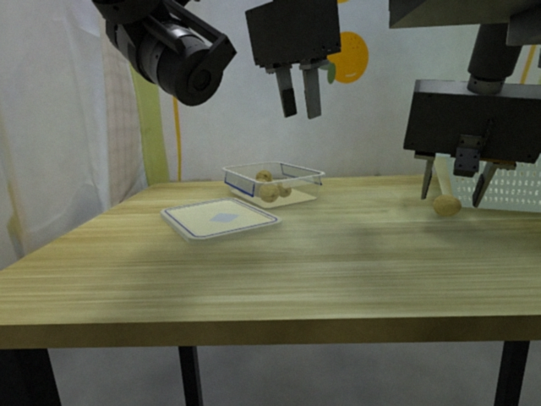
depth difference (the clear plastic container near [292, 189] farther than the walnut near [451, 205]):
10.7 cm
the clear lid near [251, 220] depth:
53.5 cm
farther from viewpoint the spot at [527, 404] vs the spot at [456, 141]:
the spot at [527, 404]
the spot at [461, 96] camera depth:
40.8 cm
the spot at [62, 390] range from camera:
119.3 cm
